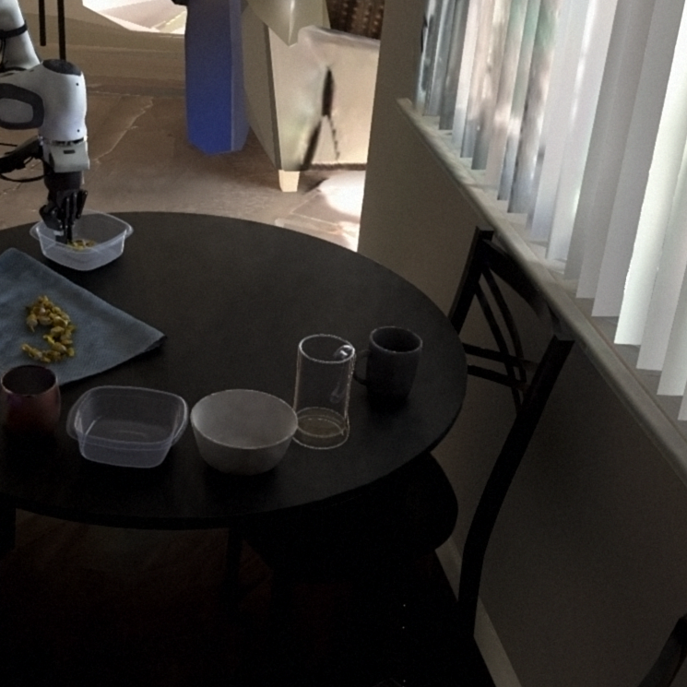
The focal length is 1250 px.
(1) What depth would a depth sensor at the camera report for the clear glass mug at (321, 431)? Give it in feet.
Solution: about 6.3 ft
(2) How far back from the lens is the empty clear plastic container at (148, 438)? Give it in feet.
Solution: about 6.3 ft
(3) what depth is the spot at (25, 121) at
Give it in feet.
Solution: about 7.4 ft
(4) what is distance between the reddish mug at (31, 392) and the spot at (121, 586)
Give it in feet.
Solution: about 3.1 ft
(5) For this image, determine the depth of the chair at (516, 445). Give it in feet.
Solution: about 7.1 ft
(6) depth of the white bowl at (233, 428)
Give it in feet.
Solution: about 6.4 ft
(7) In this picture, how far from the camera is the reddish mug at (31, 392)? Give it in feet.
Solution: about 6.3 ft
